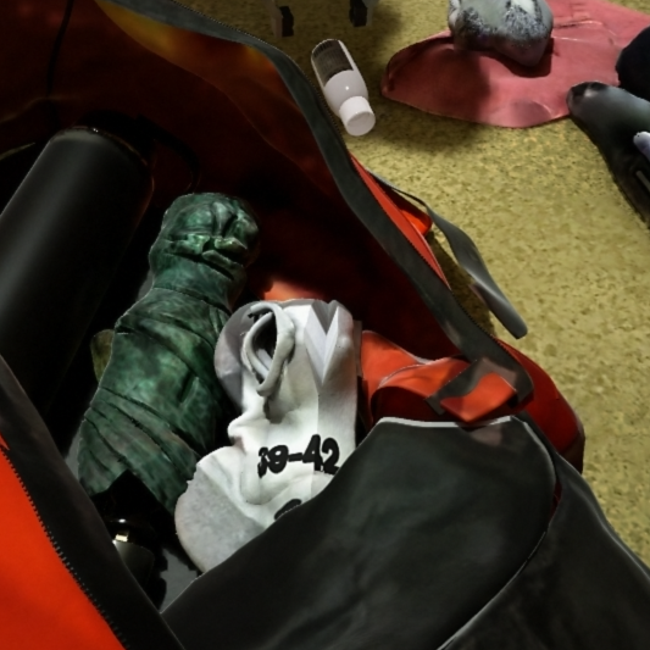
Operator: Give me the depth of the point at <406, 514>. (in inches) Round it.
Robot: approx. 10 inches
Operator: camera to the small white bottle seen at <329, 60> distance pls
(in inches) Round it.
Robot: approx. 21 inches
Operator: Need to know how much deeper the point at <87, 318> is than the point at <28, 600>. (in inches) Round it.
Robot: approx. 9 inches
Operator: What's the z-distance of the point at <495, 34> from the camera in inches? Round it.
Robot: approx. 22 inches
